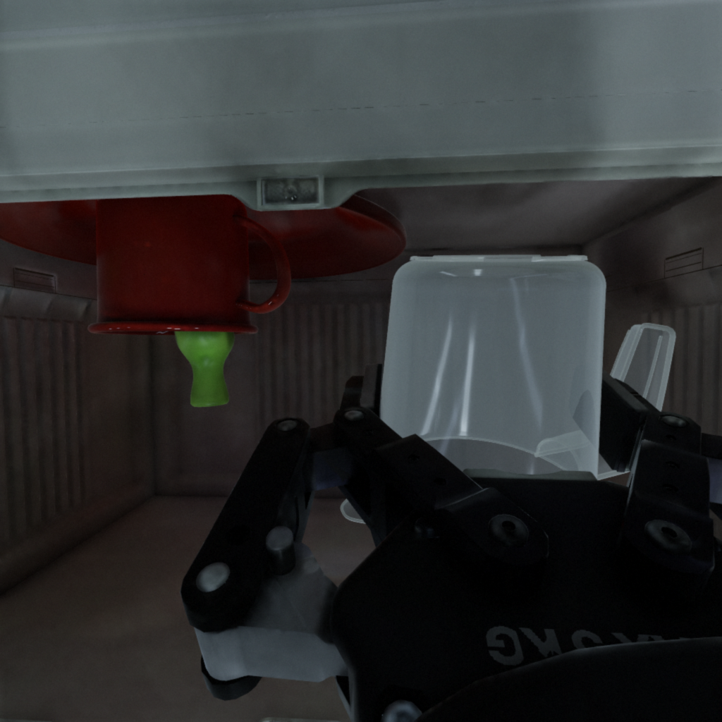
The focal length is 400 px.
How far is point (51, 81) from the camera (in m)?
0.130
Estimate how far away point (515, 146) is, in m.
0.121
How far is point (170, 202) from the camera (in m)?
0.202
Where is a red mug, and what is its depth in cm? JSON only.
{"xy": [166, 282], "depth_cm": 20.2}
